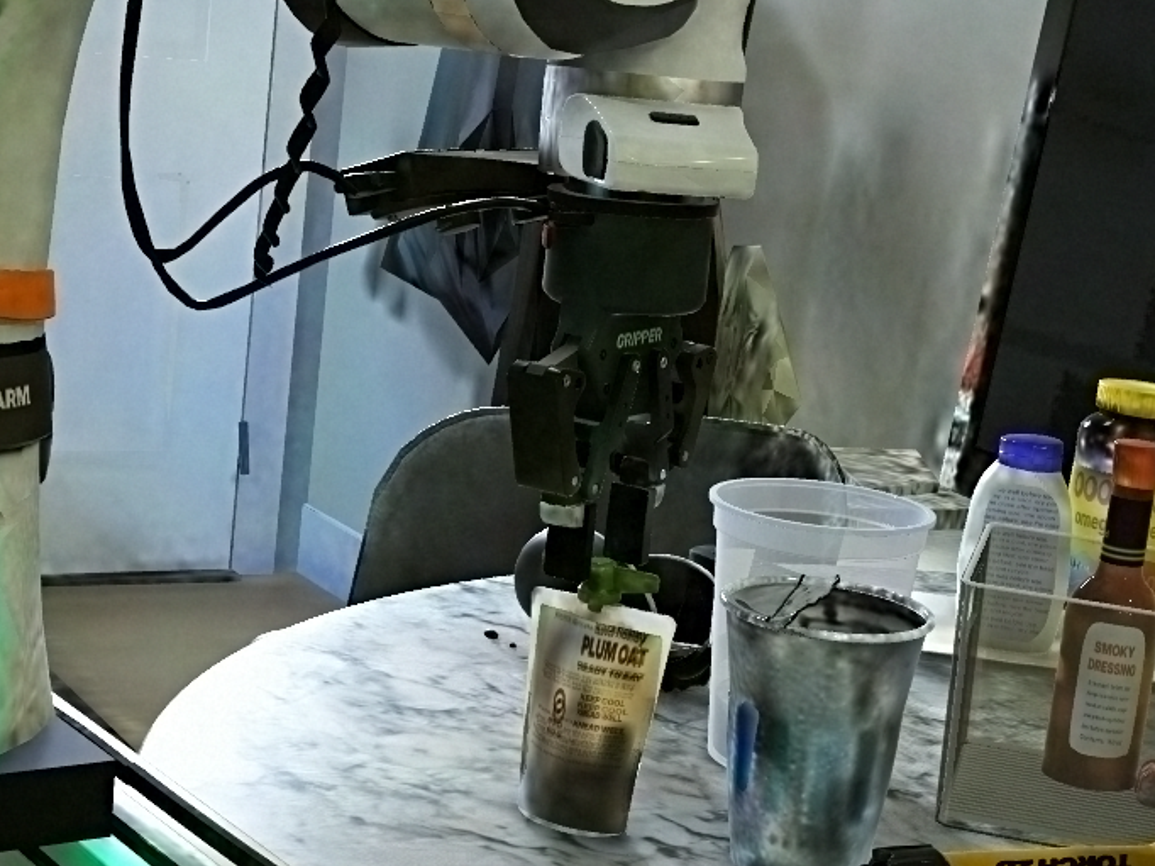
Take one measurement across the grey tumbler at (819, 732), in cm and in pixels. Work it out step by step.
Real size ≈ 7.7 cm
Endpoints: (728, 732), (900, 732)
Size in the image = 900 - 728 = 172 px
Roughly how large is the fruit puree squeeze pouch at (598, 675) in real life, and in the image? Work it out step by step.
Real size ≈ 13.0 cm
Endpoints: (587, 835), (607, 557)
Size in the image = √((607 - 587)² + (835 - 557)²) = 279 px
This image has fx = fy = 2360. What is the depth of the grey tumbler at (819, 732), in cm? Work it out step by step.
Distance from the camera = focal length × real size / size in the image = 2360 × 7.7 / 172 = 105.7 cm
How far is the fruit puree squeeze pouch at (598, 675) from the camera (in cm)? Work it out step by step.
Distance from the camera = focal length × real size / size in the image = 2360 × 13.0 / 279 = 110.0 cm
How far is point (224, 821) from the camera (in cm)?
91.3
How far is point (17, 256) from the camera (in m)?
0.764
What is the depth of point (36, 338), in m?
0.786
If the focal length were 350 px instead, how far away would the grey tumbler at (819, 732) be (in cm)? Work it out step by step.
Distance from the camera = focal length × real size / size in the image = 350 × 7.7 / 172 = 15.7 cm
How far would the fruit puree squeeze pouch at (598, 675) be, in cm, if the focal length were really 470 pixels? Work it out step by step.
Distance from the camera = focal length × real size / size in the image = 470 × 13.0 / 279 = 21.9 cm
